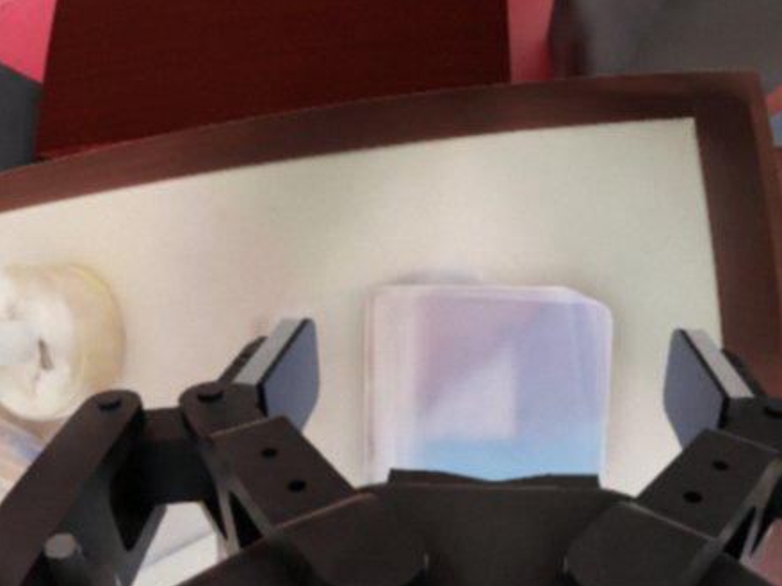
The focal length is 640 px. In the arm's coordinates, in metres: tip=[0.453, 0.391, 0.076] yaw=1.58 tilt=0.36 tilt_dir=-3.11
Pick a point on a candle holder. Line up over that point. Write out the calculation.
Candle holder: at (38, 321)
Going straight down, the gripper lands at: (492, 343)
Error right in the picture ≈ -0.151 m
Error up in the picture ≈ -0.001 m
Picture right, in the arm's axes = (cos(yaw), sin(yaw)) = (cos(1.58), sin(1.58)) = (-0.009, 1.000)
Picture up, in the arm's axes = (-sin(yaw), cos(yaw)) = (-1.000, -0.009)
Move = error right × picture right + error up × picture up = -0.151 × (-0.009, 1.000) + (-0.001) × (-1.000, -0.009) = (0.002, -0.151) m
Goal = tip + move = (0.453, 0.391) + (0.002, -0.151) = (0.455, 0.240) m
Length of the move = √(0.002² + (-0.151)²) = 0.151 m
Lined up to begin with (within 0.02 m)? 0.151 ≥ 0.02, so no
